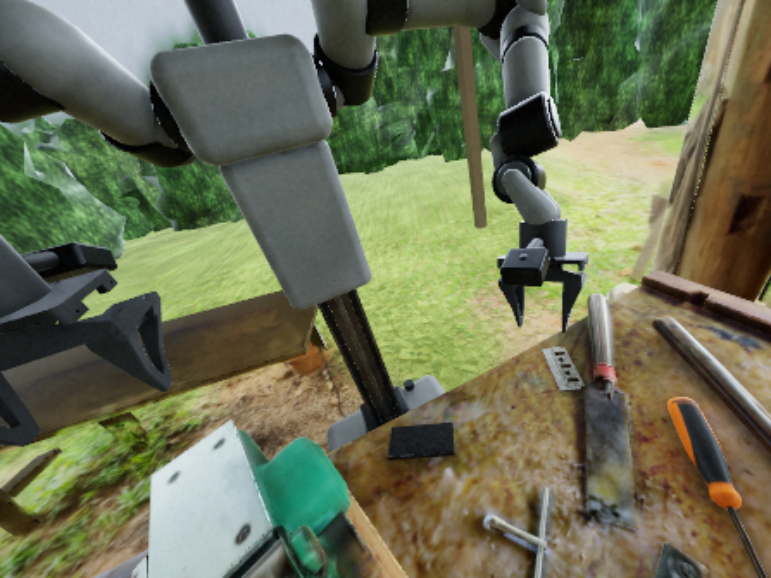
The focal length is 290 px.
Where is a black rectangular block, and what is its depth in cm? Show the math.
Location: (421, 446)
Endpoints: (390, 443), (453, 439)
Apparent size = √((453 − 390)² + (443 − 439)²) = 63 px
Real size ≈ 8.5 cm
Depth = focal length × real size ÷ apparent size = 290 × 8.5 ÷ 63 = 39.1 cm
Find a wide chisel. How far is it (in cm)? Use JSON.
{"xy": [608, 499], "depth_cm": 30.0}
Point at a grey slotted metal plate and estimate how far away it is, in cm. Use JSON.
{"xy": [557, 375], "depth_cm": 43.6}
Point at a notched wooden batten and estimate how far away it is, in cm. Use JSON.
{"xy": [766, 318], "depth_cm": 42.7}
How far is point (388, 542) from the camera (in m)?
0.31
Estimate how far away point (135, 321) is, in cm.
20.7
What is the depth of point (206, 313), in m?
1.56
